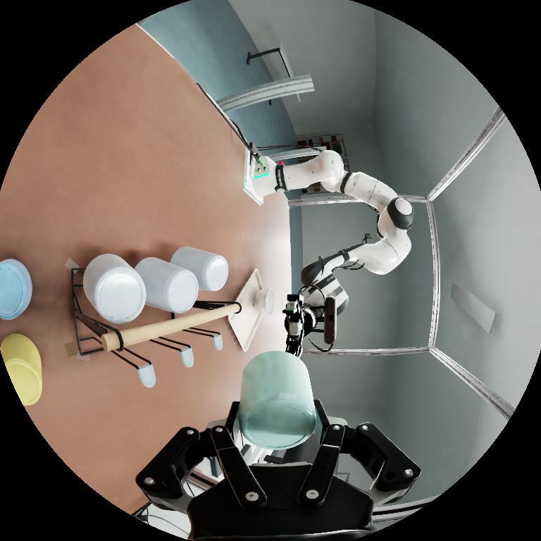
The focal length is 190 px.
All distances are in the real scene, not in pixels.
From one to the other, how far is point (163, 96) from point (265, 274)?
840 millimetres

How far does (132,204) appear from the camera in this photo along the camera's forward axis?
0.292m

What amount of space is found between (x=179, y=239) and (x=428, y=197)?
1.607 m

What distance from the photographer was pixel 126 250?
286mm

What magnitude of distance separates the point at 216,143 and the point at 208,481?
100.7 centimetres

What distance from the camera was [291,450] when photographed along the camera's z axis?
2.848 feet

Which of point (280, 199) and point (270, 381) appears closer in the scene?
point (270, 381)

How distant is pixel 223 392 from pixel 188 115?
87.0 cm

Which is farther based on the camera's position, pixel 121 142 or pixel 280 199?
pixel 280 199

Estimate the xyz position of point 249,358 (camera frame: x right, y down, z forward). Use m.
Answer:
(-0.088, 0.370, 0.759)

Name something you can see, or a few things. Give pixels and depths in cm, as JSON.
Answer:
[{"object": "white round container", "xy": [267, 308], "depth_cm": 87.5}, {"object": "mint green cup", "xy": [286, 392], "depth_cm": 12.0}, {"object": "pale grey cup", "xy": [118, 300], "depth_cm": 14.4}, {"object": "black wire cup rack", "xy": [134, 337], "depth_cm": 13.7}]

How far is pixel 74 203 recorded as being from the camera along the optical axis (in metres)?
0.177

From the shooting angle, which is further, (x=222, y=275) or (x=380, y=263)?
(x=380, y=263)

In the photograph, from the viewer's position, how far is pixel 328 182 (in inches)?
28.30

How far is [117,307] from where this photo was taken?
0.144 m

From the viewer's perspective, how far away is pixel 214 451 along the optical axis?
3.26 inches

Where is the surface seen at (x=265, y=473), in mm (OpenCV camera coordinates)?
(-3, 102, 60)

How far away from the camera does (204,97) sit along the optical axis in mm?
438
